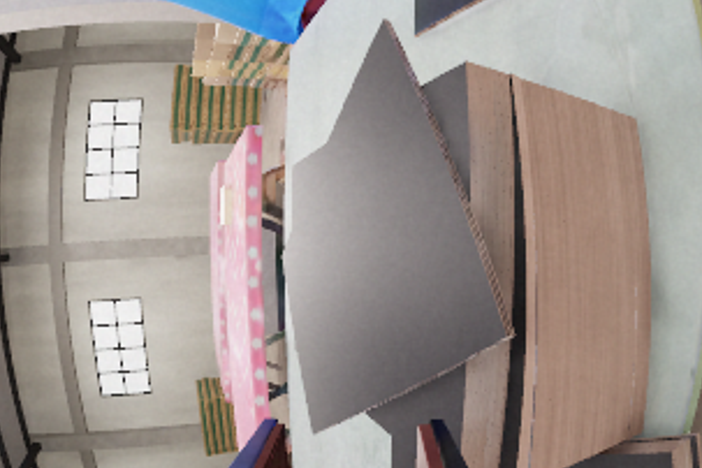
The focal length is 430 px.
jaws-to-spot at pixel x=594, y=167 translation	15 cm to the right / 11 cm up / 16 cm forward
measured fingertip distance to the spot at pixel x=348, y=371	28 cm
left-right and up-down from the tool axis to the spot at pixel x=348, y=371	2 cm to the left / 6 cm down
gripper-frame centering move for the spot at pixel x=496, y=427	8 cm to the right / 6 cm down
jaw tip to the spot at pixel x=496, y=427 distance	17 cm
